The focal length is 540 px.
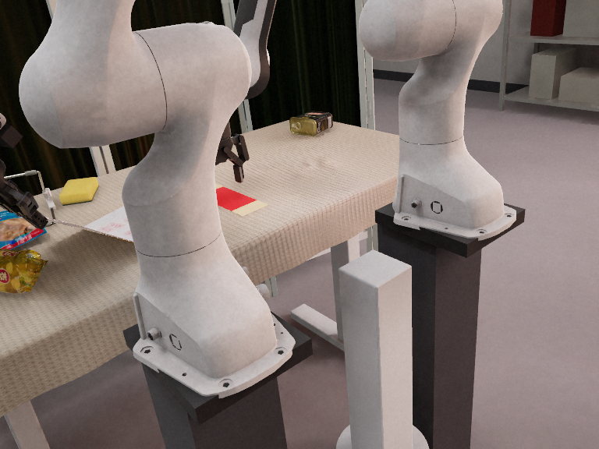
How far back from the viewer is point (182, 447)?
776mm

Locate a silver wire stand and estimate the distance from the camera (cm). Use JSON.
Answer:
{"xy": [47, 192], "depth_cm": 125.2}

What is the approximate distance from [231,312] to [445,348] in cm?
58.4

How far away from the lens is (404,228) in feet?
3.19

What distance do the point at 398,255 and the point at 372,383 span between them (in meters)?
0.27

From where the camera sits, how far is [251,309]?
655 mm

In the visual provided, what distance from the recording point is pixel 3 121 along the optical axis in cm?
84.3

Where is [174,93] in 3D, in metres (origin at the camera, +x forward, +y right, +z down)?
(0.575, -0.132, -0.139)

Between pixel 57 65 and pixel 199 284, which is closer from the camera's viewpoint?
pixel 57 65

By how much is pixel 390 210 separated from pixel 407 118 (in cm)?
17.9

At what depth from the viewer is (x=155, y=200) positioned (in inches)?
24.08

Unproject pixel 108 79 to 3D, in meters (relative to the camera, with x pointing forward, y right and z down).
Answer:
(0.532, -0.187, -0.143)

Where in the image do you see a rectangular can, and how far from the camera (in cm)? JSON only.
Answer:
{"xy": [319, 125], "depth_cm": 154.1}

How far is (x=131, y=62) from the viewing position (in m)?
0.54

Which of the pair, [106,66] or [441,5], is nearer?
[106,66]

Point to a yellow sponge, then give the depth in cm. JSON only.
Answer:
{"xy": [81, 188], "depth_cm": 127.0}

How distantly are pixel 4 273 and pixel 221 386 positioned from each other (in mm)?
489

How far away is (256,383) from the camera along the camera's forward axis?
0.64m

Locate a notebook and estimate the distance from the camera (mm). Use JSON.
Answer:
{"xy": [121, 228], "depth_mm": 1100}

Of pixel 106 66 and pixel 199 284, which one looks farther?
pixel 199 284

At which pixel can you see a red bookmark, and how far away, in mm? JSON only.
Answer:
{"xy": [235, 204], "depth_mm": 1159}

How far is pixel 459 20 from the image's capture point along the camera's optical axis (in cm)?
83.5
